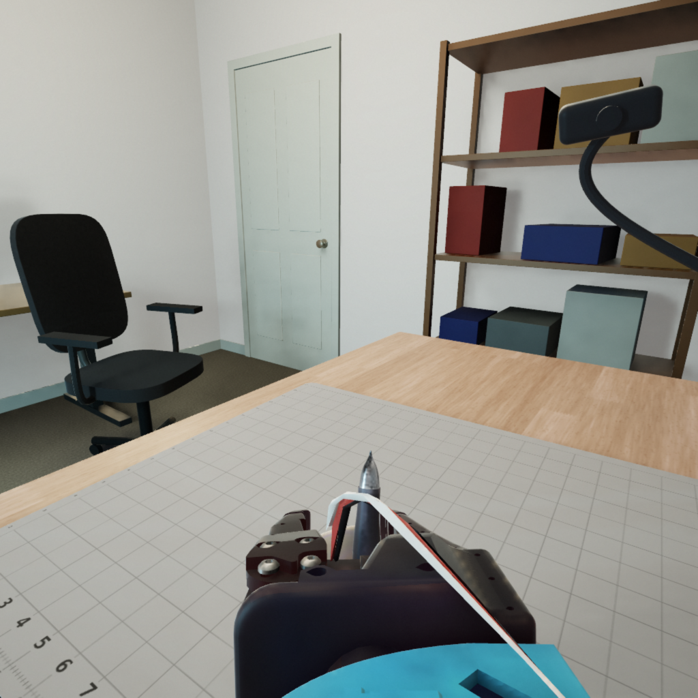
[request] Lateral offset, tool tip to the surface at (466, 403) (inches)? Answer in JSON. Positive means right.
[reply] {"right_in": 6}
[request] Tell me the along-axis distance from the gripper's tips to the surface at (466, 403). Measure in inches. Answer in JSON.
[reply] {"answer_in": 16}
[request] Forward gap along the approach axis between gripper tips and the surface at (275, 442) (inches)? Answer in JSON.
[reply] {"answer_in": 12}
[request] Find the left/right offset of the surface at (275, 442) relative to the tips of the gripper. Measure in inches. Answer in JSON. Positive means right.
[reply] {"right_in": -3}
